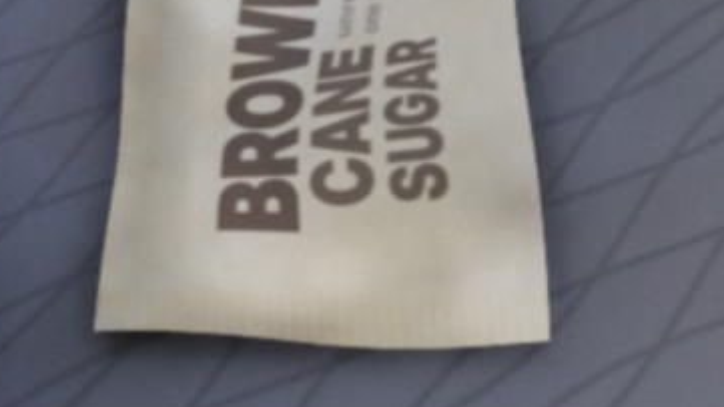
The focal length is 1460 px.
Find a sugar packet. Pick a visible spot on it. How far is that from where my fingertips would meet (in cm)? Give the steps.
Where the fingertips would meet: at (381, 147), depth ~ 11.1 cm
Sugar packet: at (329, 99), depth ~ 17.1 cm
Forward = object depth - fingertip depth = 17.1 - 11.1 = 6.0 cm
Right of the fingertips ~ -0.2 cm
Down from the fingertips ~ -0.4 cm
Straight-line distance = sqrt(forward**2 + right**2 + down**2) = sqrt(6.0**2 + (-0.2)**2 + (-0.4)**2) = 6.0 cm
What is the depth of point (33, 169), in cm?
16.9
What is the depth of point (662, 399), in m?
0.157
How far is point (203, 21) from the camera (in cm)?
17.4
